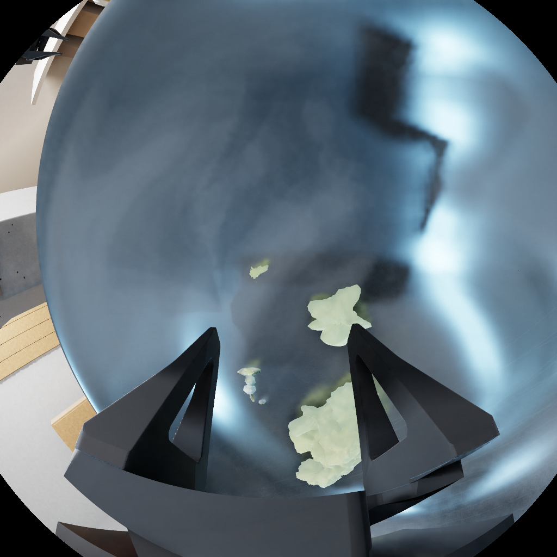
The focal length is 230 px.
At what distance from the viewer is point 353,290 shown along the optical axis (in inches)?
4.49

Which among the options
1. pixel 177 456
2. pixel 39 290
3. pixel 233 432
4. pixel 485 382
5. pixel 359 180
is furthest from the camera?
pixel 39 290

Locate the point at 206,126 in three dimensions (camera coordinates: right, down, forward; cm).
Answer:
(-2.1, -4.5, 5.6)

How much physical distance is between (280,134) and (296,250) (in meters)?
0.05

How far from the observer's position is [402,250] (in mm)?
96

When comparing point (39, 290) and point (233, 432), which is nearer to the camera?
point (233, 432)

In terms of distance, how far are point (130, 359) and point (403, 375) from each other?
0.14 metres

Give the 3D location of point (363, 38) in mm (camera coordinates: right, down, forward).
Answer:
(21, -59, 33)

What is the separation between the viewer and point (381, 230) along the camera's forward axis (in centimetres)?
9.3

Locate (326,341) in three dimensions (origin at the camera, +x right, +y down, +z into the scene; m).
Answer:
(0.028, 0.036, 0.131)

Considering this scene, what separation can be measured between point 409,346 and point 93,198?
0.17 meters

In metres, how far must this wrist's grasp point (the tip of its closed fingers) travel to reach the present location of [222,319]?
0.04

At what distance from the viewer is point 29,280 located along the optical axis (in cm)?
28.7

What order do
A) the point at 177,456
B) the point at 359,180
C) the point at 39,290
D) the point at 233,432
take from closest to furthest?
the point at 177,456 → the point at 359,180 → the point at 233,432 → the point at 39,290

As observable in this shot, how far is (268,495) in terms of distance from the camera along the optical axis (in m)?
0.14

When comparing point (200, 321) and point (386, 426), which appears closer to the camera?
point (386, 426)

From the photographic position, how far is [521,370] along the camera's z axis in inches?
3.18

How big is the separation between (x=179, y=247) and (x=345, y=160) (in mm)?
74

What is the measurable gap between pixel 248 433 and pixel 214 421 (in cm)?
2.9

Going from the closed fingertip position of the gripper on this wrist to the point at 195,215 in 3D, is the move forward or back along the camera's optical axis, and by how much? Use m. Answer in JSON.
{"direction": "back", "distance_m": 0.025}

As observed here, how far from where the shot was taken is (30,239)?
303mm

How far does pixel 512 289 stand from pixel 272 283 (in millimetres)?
128

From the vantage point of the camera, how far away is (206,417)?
0.09 meters

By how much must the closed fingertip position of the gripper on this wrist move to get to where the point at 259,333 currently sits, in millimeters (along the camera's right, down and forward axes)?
(-14, 5, 26)

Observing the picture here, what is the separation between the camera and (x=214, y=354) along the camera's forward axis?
0.333 feet

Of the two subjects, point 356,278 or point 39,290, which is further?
point 39,290

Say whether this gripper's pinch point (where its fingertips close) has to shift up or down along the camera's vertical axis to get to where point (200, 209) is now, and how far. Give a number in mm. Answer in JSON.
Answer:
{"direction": "up", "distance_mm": 54}
